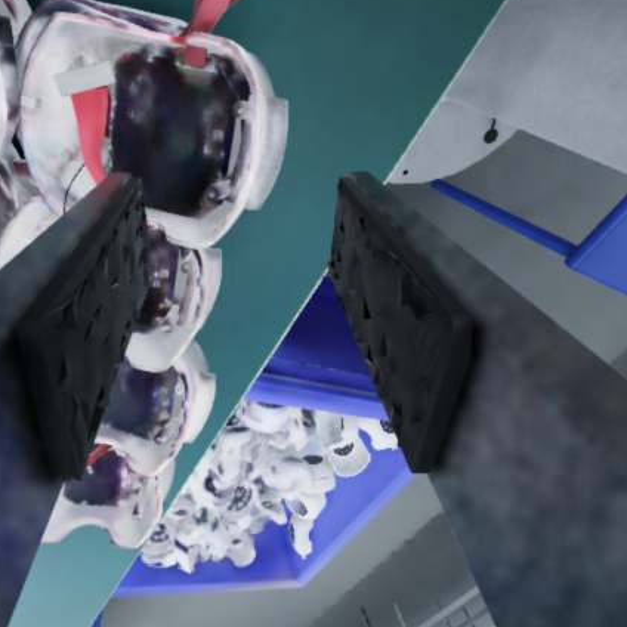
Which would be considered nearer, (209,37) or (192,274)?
(209,37)

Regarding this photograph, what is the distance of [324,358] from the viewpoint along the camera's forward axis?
71.5cm

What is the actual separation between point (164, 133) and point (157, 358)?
0.096 metres

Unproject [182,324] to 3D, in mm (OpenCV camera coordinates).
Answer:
(-61, 5, 195)

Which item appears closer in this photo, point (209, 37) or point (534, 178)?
point (209, 37)

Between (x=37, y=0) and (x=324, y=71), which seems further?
(x=324, y=71)

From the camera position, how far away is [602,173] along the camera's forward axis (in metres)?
1.449

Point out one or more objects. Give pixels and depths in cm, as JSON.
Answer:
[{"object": "white shell", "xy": [226, 468], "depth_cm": 65.8}]

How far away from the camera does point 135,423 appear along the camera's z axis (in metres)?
0.236

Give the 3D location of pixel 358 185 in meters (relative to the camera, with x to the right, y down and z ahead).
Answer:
(0.008, -0.024, 0.081)

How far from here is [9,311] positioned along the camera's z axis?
37mm

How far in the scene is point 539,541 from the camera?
0.123 ft

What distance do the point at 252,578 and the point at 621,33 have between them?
3.295 feet

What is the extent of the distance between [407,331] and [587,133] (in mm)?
530

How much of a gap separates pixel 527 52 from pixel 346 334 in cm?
48.7

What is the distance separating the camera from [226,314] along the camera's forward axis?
323 millimetres

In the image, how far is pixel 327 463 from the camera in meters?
0.839

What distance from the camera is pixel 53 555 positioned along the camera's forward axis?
0.455m
